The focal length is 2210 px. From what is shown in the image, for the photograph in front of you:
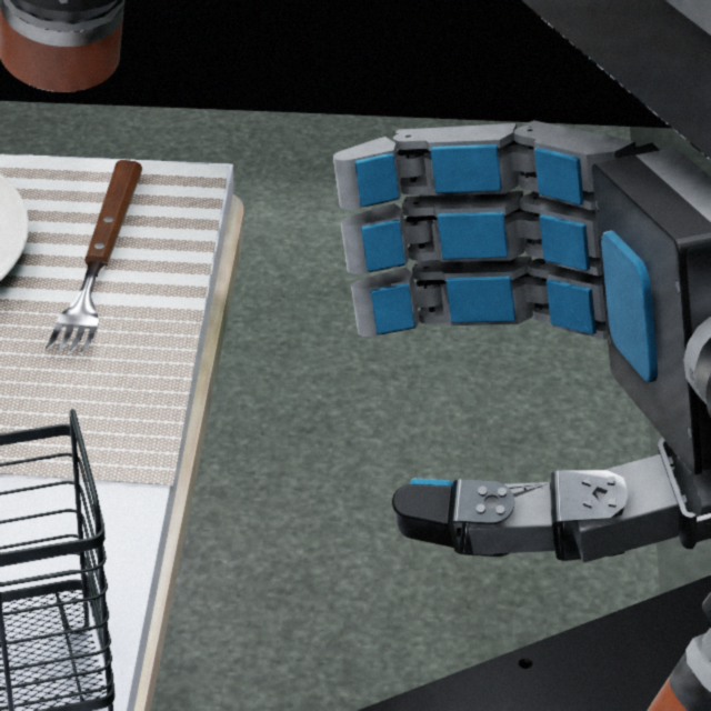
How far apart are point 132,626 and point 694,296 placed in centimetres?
37.1

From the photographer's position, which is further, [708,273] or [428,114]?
[428,114]

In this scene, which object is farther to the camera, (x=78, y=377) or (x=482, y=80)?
(x=482, y=80)

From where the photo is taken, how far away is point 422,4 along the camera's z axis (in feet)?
7.947

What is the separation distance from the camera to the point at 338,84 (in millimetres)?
2489

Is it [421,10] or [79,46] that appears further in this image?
[421,10]

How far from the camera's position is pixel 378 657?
2.045 m

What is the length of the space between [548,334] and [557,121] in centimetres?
25.1

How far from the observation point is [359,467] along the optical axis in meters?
2.257

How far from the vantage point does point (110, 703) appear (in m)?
1.009

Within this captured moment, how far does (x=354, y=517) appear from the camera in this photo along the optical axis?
2197mm

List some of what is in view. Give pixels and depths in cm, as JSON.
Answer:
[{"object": "black wire utensil holder", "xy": [51, 551], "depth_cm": 94.3}, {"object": "brown handled fork", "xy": [117, 189], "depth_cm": 136.4}]

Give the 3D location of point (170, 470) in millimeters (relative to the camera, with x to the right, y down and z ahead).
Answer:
(-98, 61, 1174)

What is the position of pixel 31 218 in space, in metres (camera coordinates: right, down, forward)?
(-0.199, -0.084, 1.359)

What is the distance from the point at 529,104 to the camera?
2489 mm

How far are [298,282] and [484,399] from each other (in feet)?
0.951

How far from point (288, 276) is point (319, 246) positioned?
0.227 ft

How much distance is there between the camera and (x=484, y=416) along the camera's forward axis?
232.4cm
